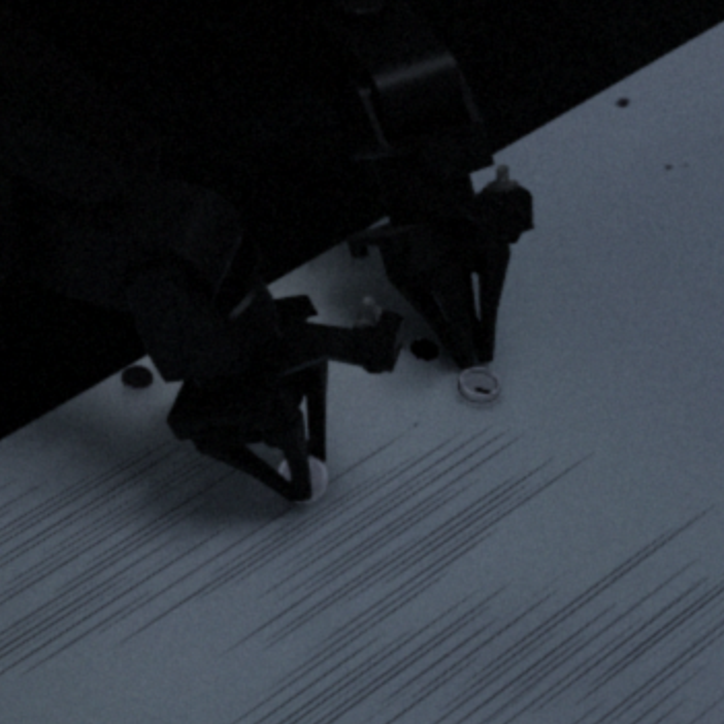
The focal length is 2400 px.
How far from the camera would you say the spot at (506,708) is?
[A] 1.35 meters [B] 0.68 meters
[A]
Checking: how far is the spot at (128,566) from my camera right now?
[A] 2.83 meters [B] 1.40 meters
[B]
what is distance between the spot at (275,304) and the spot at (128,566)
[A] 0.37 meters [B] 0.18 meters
[B]
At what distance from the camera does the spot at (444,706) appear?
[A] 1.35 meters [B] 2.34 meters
[A]
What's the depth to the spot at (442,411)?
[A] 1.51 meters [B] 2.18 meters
[A]
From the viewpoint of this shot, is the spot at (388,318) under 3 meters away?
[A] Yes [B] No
[A]
